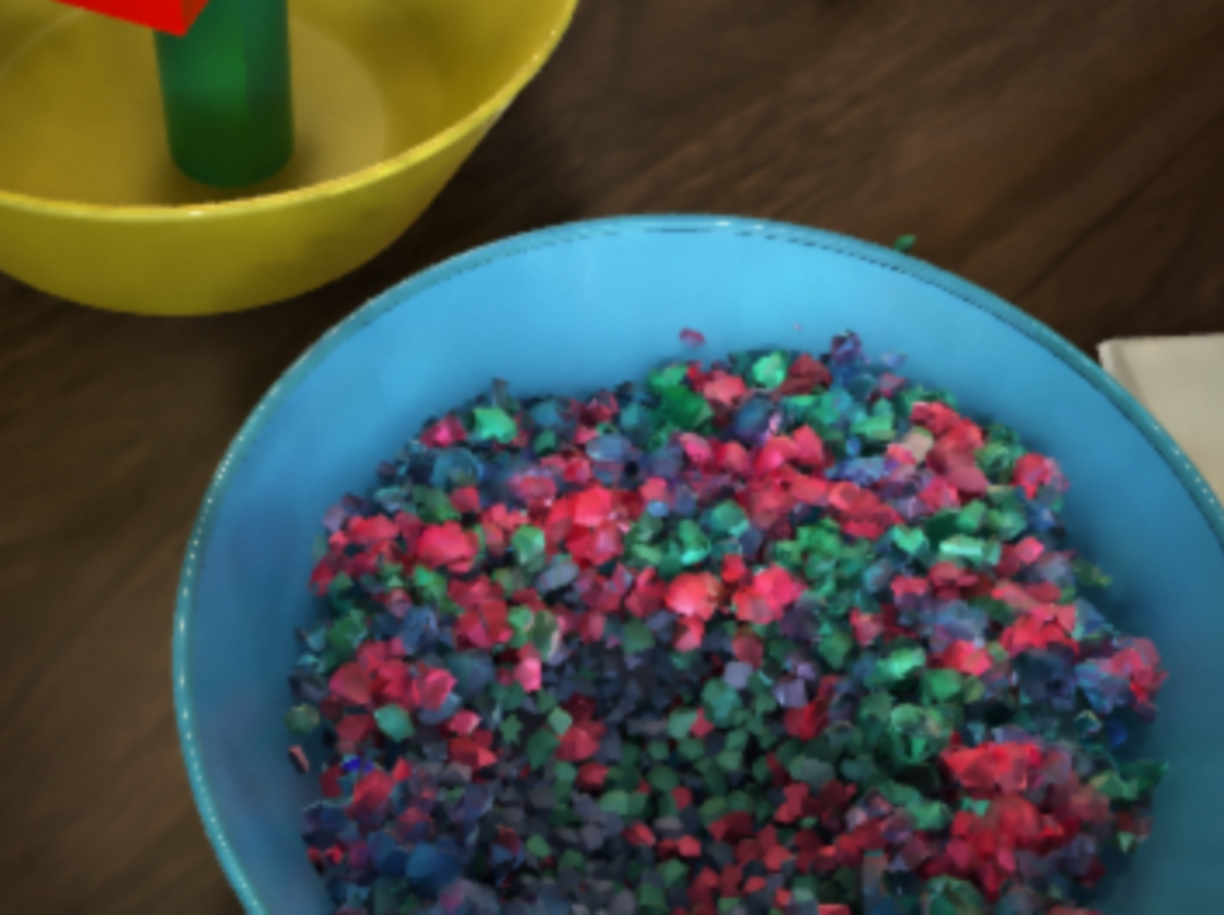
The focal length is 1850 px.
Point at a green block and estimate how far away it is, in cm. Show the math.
Pixel: (213, 123)
Edges: (156, 57), (290, 50)
Apparent size = √((290 − 156)² + (57 − 50)²) = 134 px
Physical size ≈ 2.9 cm
Distance = focal length × physical size / apparent size = 1850 × 2.9 / 134 = 40.0 cm
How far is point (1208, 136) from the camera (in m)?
0.468
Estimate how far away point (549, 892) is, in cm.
29.1
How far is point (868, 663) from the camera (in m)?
0.320
